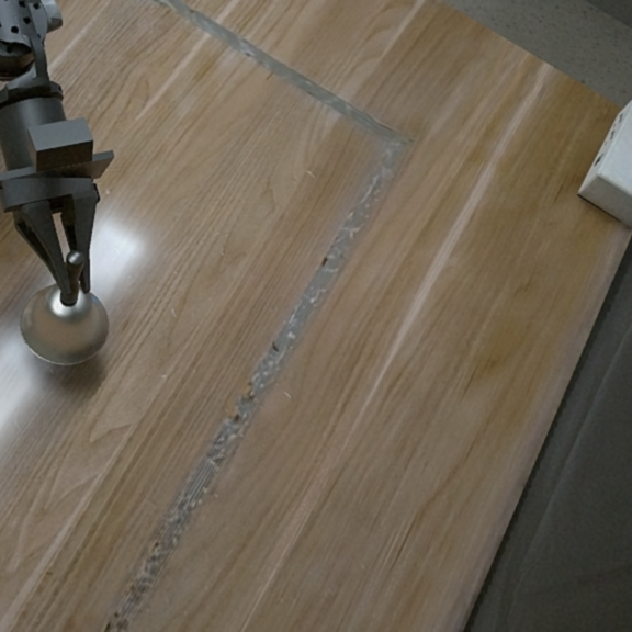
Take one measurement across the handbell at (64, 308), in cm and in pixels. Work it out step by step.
True span: about 7.4 cm
Opposite edges: (41, 289), (104, 343)
Apparent span = sqrt((104 - 41)^2 + (343 - 289)^2) = 83 px
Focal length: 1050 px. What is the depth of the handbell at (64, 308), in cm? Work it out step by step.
Depth = focal length * true span / apparent span = 1050 * 7.4 / 83 = 93.6 cm
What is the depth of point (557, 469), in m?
0.982
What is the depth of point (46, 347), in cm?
90.6
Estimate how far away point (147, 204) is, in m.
1.052
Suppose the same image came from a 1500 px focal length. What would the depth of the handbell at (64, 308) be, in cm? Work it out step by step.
Depth = focal length * true span / apparent span = 1500 * 7.4 / 83 = 133.7 cm
